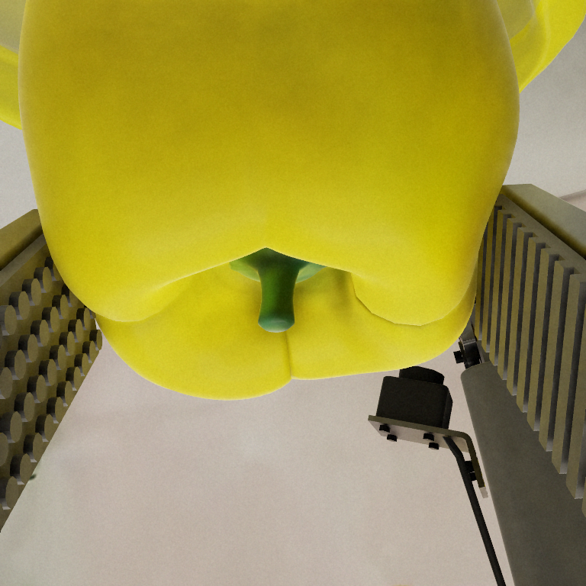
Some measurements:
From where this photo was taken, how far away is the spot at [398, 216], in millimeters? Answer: Estimated at 75 millimeters.
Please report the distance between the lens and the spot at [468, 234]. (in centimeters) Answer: Somewhere near 8.2 centimeters.
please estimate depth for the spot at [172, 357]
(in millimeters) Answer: Approximately 106 millimeters.
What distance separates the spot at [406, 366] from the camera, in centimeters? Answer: The depth is 11.3 centimeters.
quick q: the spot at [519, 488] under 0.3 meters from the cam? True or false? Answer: true
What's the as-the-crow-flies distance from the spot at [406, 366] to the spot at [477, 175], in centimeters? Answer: About 4.1 centimeters, straight-line.
